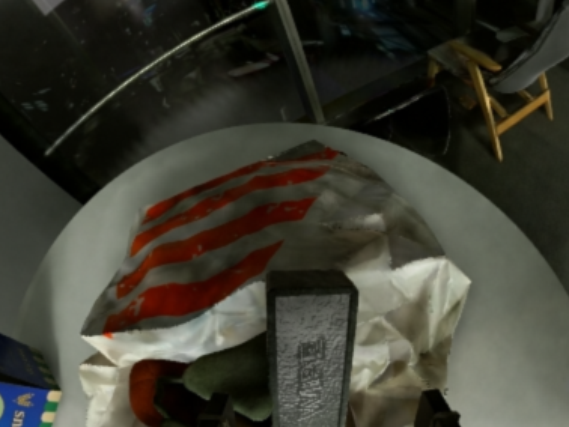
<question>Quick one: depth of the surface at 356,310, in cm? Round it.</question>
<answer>15 centimetres.</answer>
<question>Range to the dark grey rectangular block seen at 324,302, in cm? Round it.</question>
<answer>I'd estimate 15 centimetres.</answer>
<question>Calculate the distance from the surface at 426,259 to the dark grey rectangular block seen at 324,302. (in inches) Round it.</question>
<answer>approx 3 inches</answer>
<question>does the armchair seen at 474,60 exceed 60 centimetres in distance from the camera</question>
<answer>yes</answer>
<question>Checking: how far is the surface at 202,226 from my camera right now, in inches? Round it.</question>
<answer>9 inches, roughly.</answer>
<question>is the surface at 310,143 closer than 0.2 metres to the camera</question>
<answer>no</answer>
